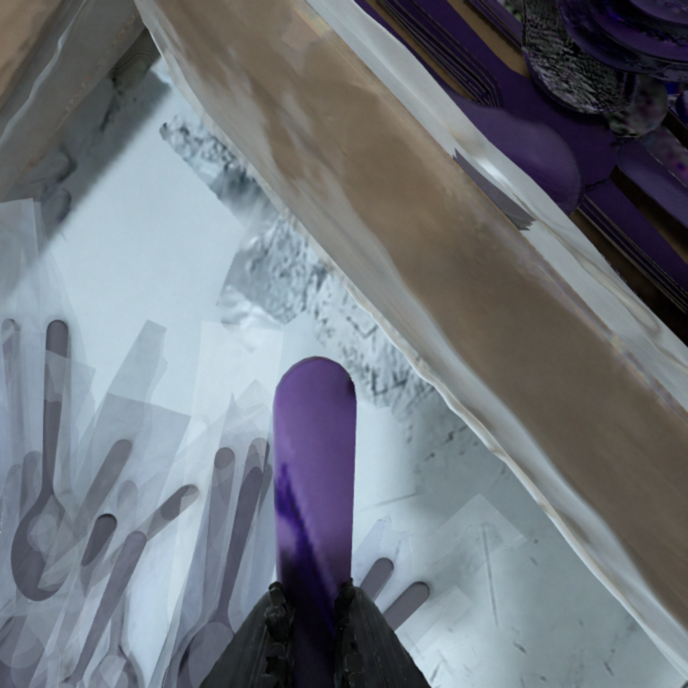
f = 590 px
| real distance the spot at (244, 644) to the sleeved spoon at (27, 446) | 30 cm |
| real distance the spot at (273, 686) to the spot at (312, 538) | 2 cm |
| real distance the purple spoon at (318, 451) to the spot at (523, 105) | 21 cm |
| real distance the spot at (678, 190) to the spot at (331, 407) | 21 cm |
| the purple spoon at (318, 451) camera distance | 8 cm |
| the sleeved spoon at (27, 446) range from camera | 32 cm |
